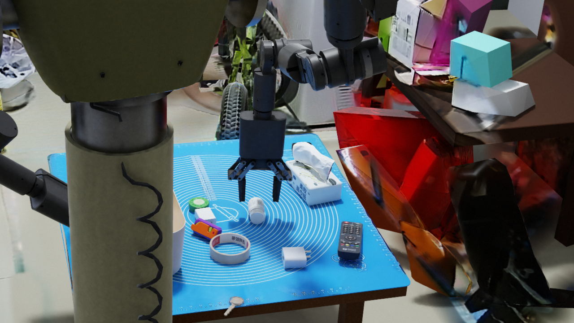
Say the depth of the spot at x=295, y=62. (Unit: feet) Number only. 6.4
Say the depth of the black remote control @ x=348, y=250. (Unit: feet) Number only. 7.1
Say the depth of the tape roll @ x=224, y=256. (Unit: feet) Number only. 7.0
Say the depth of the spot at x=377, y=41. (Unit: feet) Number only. 6.0
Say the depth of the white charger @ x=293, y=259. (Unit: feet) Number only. 7.0
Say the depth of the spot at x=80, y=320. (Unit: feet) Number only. 5.3
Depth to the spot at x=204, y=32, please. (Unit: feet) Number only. 4.6
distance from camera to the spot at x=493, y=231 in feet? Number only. 9.0
